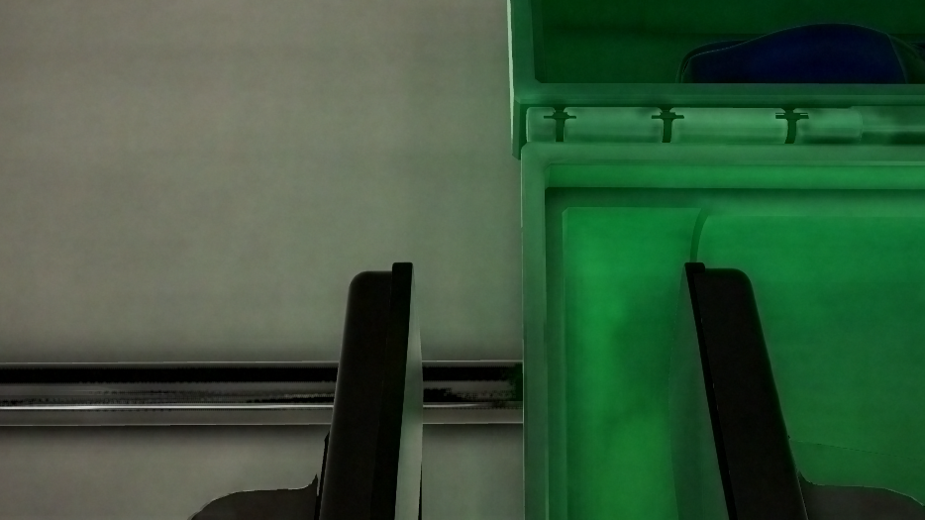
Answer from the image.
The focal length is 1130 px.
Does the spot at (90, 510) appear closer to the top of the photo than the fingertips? no
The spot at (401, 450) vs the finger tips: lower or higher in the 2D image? lower
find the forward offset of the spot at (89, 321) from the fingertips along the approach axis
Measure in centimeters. 4.4 cm
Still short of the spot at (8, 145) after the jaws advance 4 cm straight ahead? yes
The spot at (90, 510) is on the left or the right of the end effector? left
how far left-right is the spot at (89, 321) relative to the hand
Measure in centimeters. left 7.3 cm
